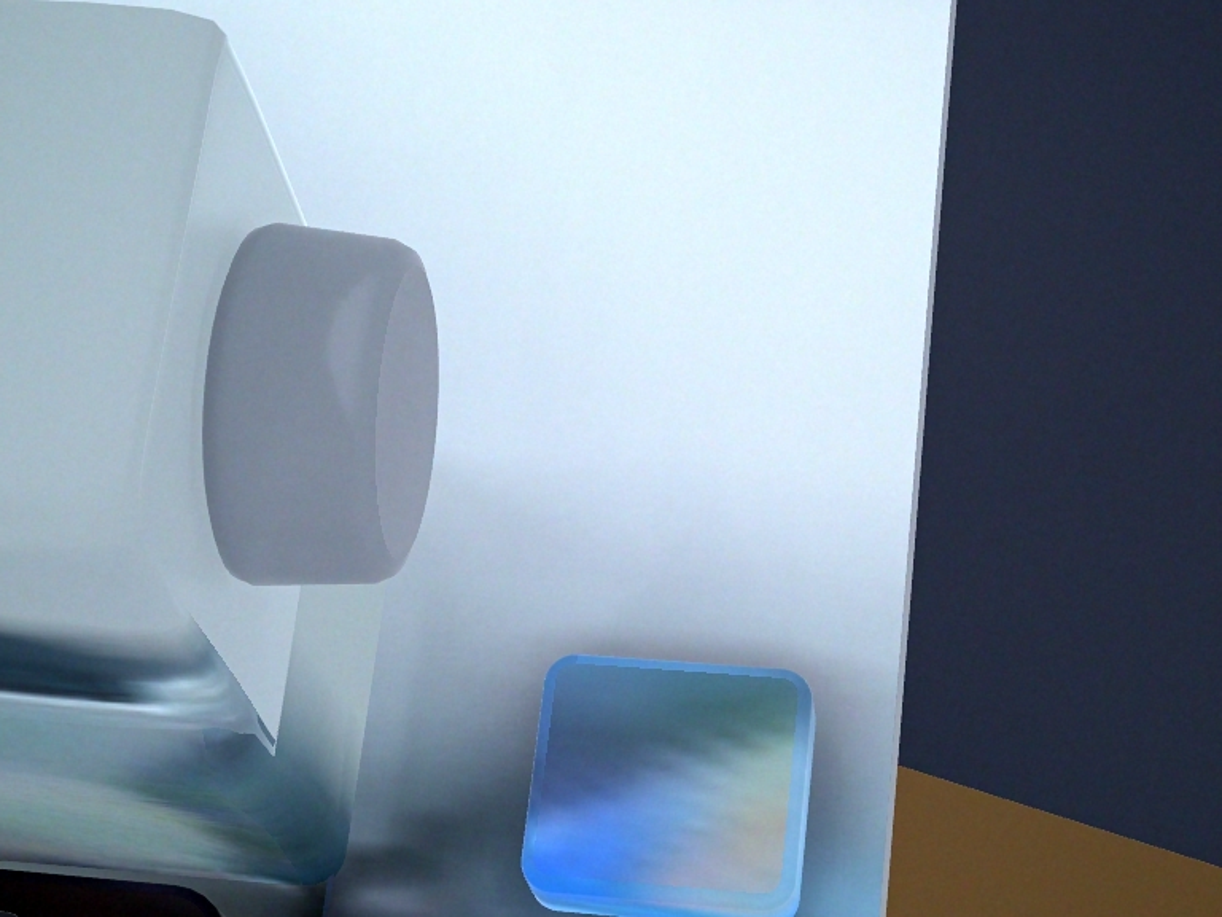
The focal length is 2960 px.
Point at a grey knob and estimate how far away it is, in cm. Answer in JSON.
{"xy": [295, 432], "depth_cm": 59.0}
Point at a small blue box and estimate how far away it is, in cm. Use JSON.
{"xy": [621, 822], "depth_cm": 73.0}
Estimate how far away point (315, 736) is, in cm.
71.9
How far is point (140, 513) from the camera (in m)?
0.565
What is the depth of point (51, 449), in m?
0.561
